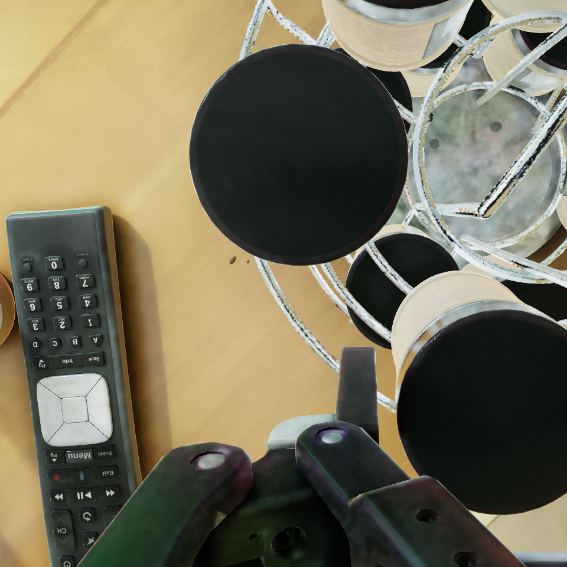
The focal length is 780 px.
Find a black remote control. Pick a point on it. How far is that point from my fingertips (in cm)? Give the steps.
Where the fingertips would meet: at (504, 379), depth ~ 17.3 cm
Black remote control: at (75, 485), depth ~ 38.3 cm
Ahead = object depth - fingertip depth = 38.3 - 17.3 = 21.0 cm
Right of the fingertips ~ -17.6 cm
Down from the fingertips ~ 7.8 cm
Total distance = sqrt(ahead**2 + right**2 + down**2) = sqrt(21.0**2 + (-17.6)**2 + 7.8**2) = 28.5 cm
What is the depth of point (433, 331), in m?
0.17
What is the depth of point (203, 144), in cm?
15.7
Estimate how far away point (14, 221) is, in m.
0.37
